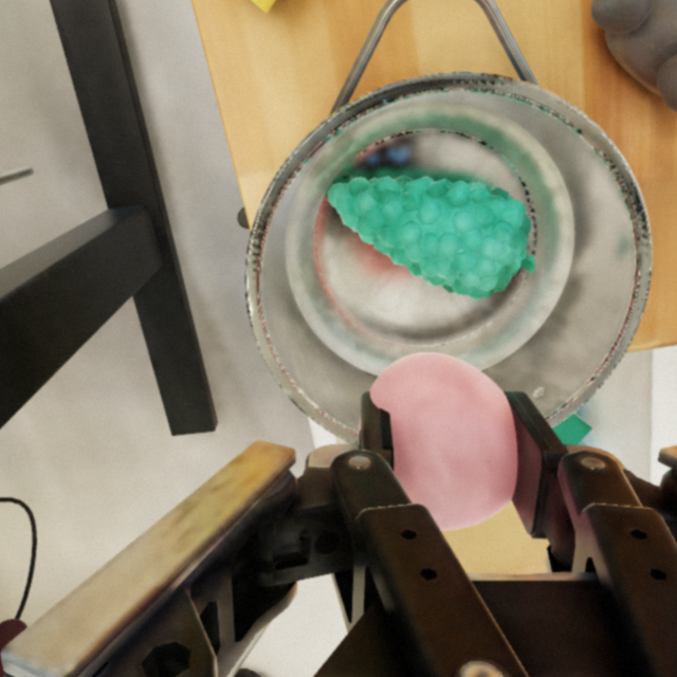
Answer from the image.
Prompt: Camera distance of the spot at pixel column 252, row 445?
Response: About 11.8 cm

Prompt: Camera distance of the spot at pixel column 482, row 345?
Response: About 26.4 cm

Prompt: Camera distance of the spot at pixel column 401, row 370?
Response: About 15.5 cm

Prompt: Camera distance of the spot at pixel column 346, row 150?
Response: About 23.4 cm

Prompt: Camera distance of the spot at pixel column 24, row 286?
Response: About 48.4 cm

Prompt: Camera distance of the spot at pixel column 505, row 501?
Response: About 14.8 cm

